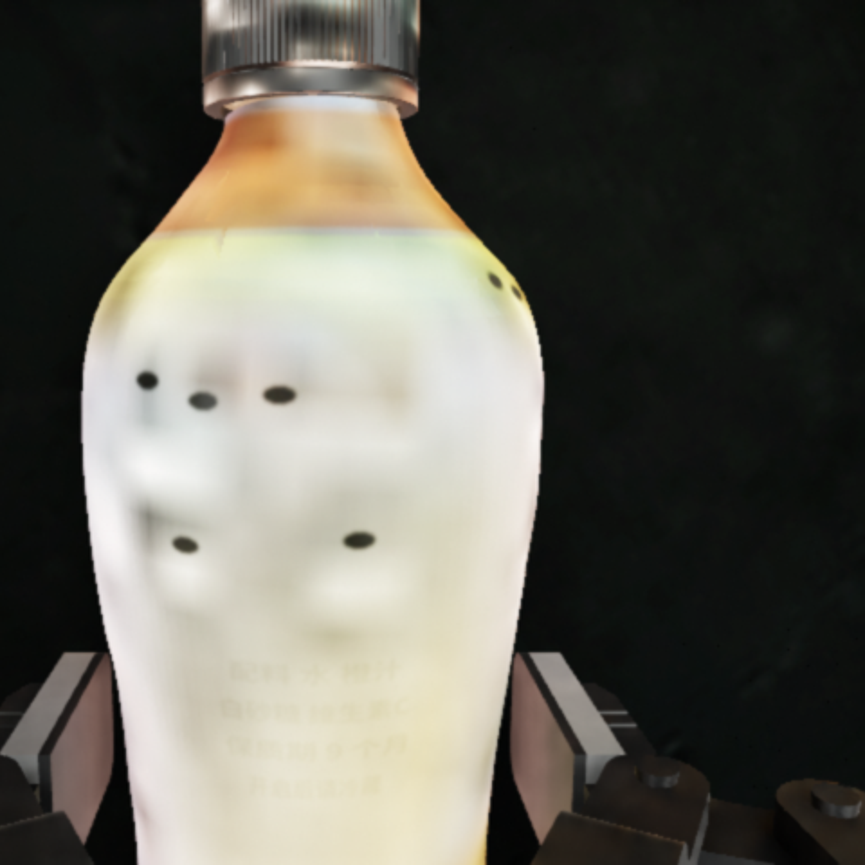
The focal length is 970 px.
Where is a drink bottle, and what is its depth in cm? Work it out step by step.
Pixel: (310, 714)
Edges: (84, 480), (538, 480)
Apparent size = 538 - 84 = 454 px
Real size ≈ 6.1 cm
Depth = focal length * real size / apparent size = 970 * 6.1 / 454 = 13.0 cm
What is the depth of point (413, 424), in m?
0.12
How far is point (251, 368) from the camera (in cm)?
11.3
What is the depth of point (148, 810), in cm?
14.0
